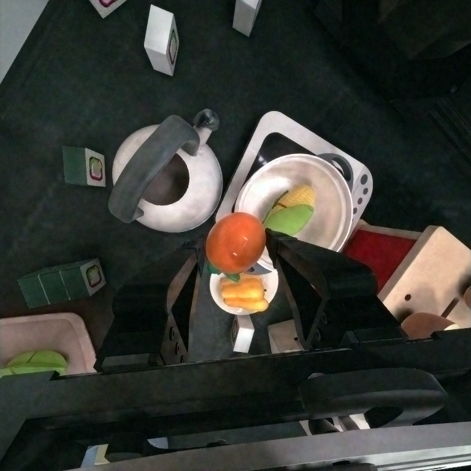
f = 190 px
To get my fingers lined up with the kettle at (179,176), which way and how far do I move sideways?
A. 6.1 cm left
B. 6.1 cm right
Answer: A
Suppose you drive the end effector forward by 20 cm. Would you still come up short of the kettle at (179,176)?
A. Yes
B. No
Answer: B
